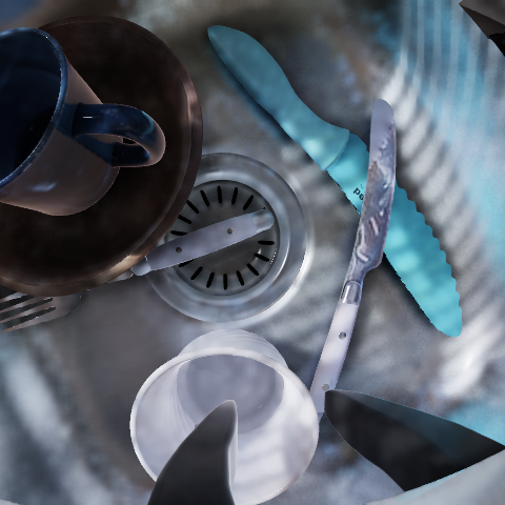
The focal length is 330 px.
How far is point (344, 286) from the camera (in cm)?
19.0
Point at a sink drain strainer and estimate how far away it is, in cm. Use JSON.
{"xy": [273, 188], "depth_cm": 21.2}
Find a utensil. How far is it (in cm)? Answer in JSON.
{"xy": [192, 244], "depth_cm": 21.0}
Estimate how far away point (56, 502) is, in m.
0.16
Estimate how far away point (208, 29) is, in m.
0.20
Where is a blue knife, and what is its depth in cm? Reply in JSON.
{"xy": [265, 74], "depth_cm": 19.2}
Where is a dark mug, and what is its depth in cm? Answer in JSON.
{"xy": [16, 120], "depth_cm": 18.6}
